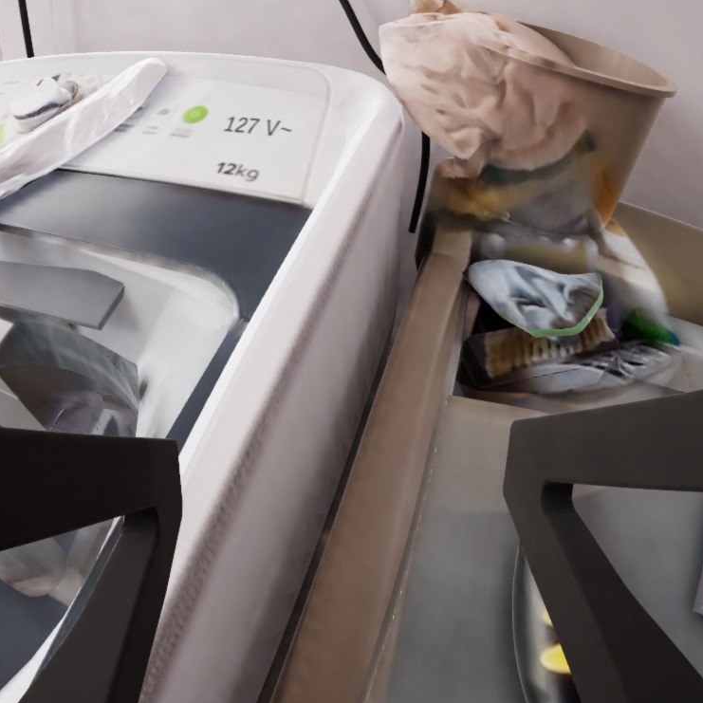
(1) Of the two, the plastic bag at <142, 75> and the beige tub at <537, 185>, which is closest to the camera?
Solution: the beige tub
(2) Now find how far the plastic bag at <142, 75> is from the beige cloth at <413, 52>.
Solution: 8.4 in
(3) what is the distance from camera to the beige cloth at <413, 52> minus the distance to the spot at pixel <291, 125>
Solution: -2.5 in
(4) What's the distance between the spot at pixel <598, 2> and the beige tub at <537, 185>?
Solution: 7.8 in
